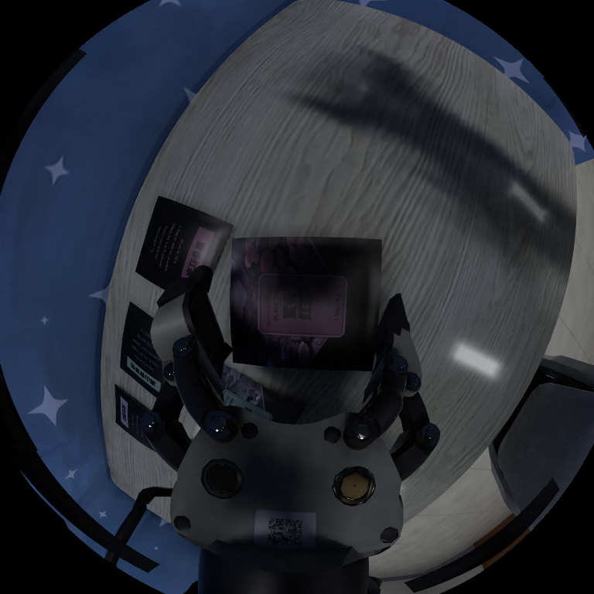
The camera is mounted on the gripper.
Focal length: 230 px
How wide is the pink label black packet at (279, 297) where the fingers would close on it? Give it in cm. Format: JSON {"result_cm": 8.9}
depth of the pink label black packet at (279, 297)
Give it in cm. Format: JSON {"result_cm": 13.0}
